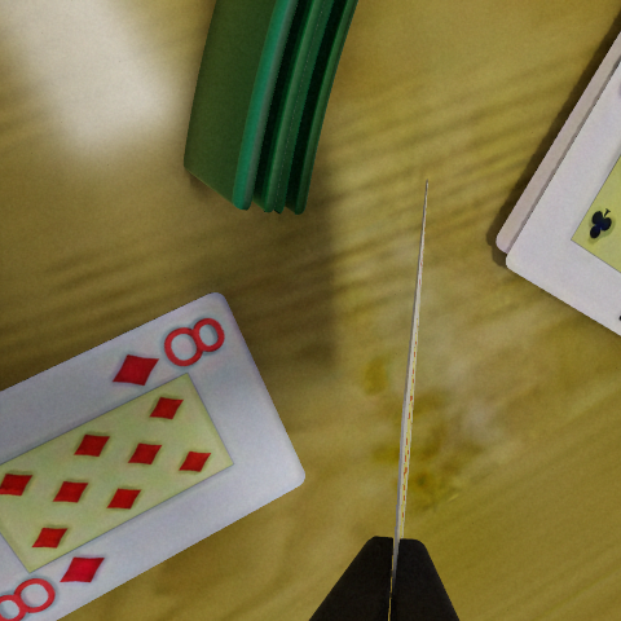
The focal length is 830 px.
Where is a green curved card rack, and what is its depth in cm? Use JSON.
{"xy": [263, 71], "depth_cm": 15.2}
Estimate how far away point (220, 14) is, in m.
0.177
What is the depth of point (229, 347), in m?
0.209
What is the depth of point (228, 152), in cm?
16.2
